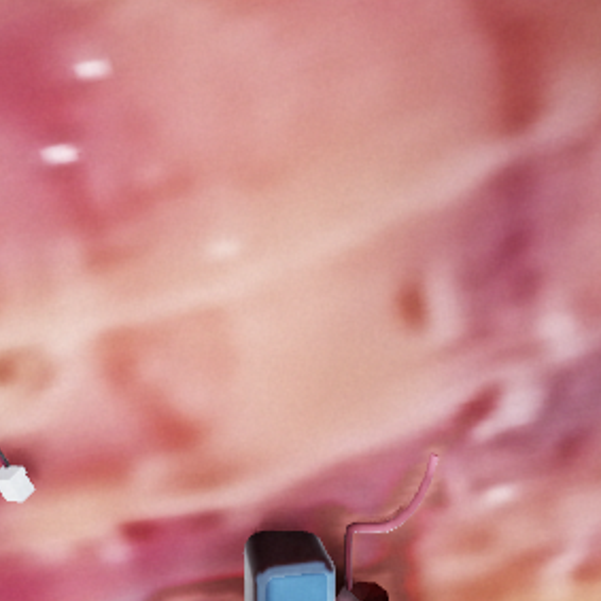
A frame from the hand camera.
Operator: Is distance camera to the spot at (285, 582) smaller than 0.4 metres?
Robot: yep
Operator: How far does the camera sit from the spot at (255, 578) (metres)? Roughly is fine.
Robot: 0.19 metres
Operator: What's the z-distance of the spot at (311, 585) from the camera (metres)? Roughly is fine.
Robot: 0.19 metres
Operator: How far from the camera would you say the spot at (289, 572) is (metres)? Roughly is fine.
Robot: 0.19 metres
